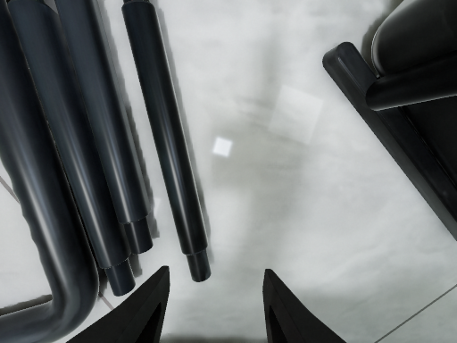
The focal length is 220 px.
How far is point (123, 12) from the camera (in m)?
0.182
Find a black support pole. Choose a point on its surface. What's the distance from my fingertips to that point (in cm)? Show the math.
Where the fingertips would meet: pixel (217, 277), depth ≈ 10.6 cm
Black support pole: pixel (173, 157), depth ≈ 20.1 cm
Forward = object depth - fingertip depth = 20.1 - 10.6 = 9.5 cm
Right of the fingertips ≈ -4.4 cm
Down from the fingertips ≈ -6.3 cm
Distance = √(forward² + right² + down²) = √(9.5² + (-4.4)² + (-6.3)²) = 12.2 cm
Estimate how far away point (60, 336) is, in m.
0.203
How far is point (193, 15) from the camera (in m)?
0.211
